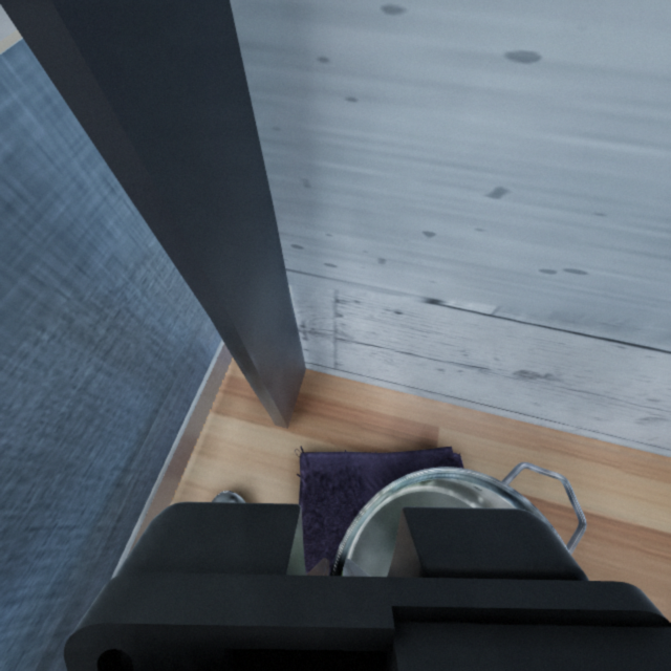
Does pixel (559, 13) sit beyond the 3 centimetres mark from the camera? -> Yes
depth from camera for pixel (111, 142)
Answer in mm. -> 48 millimetres
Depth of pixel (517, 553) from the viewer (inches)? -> 1.6 inches
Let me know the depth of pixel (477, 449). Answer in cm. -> 22.8 centimetres
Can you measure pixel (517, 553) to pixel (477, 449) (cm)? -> 20.8 centimetres
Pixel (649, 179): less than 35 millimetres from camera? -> No
